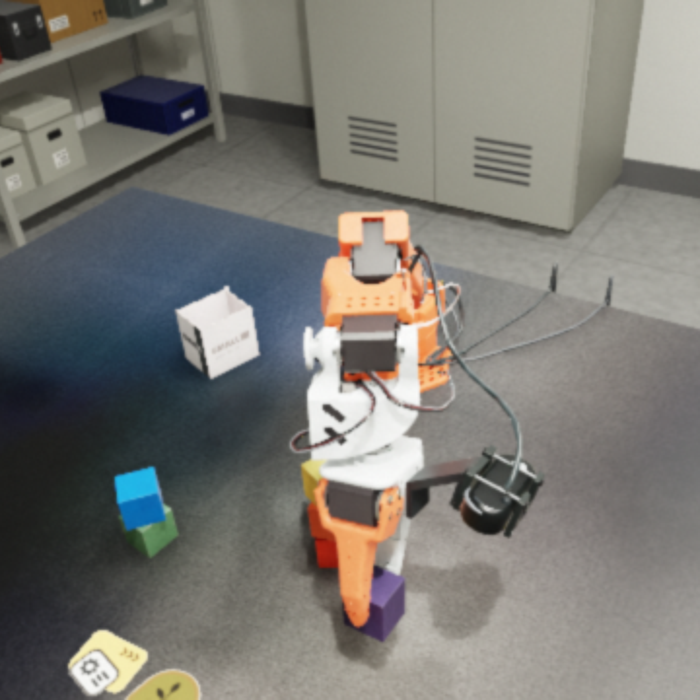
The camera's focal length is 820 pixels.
Please work out how wide the white open box at (x=222, y=323) is.

7.7 centimeters

What is the distance between the camera and the blue cube at (x=139, y=502)?

59.8 centimeters

